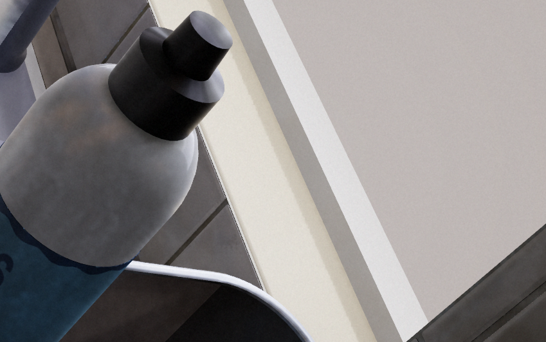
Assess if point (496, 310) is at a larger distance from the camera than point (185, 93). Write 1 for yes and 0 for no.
1
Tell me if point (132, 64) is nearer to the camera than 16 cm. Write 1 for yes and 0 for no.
0
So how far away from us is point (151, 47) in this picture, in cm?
~31 cm
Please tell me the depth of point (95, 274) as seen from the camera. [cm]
~33 cm
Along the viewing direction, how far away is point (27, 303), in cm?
~34 cm
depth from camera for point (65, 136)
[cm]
~31 cm
